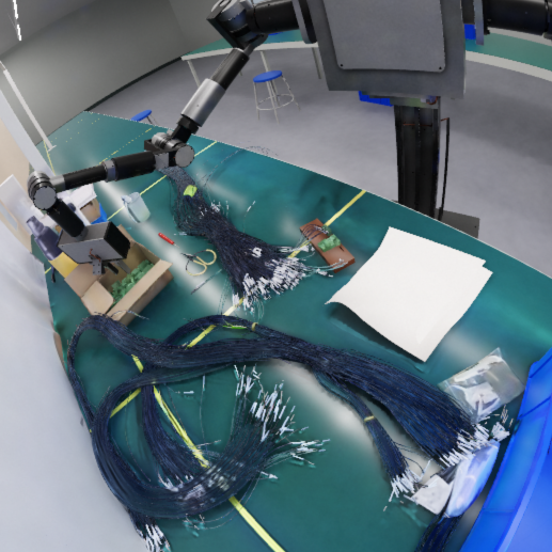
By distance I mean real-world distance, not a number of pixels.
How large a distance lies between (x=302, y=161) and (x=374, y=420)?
2.21m

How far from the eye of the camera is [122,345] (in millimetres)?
573

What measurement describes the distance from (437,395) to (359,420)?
12.8 cm

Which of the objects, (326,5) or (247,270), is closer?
(326,5)

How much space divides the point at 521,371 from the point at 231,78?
35.60 inches

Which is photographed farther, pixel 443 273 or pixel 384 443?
pixel 443 273

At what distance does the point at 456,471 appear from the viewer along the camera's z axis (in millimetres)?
344

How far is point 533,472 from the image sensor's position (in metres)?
0.23

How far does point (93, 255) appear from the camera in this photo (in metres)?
0.61

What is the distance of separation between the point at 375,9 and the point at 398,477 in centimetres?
77.3

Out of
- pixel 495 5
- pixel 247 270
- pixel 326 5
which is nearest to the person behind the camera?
pixel 495 5

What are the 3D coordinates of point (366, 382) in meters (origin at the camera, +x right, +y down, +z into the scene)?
(0.142, 0.168, 0.472)

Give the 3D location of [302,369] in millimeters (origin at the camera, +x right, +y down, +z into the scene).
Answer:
(47, 164, 545)

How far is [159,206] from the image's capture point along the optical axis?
1.02m

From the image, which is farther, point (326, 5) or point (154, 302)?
point (154, 302)

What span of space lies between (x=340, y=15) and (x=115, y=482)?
0.96 meters

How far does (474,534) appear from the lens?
0.923ft

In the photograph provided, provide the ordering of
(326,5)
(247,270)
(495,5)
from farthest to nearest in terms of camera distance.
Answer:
(247,270), (326,5), (495,5)

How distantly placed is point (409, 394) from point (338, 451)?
0.452 ft

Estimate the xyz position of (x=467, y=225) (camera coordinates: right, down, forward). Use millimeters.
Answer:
(751, -188, 1097)

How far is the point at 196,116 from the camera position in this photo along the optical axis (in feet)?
2.33

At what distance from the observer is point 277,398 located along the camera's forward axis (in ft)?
1.72

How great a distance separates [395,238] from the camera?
0.67m
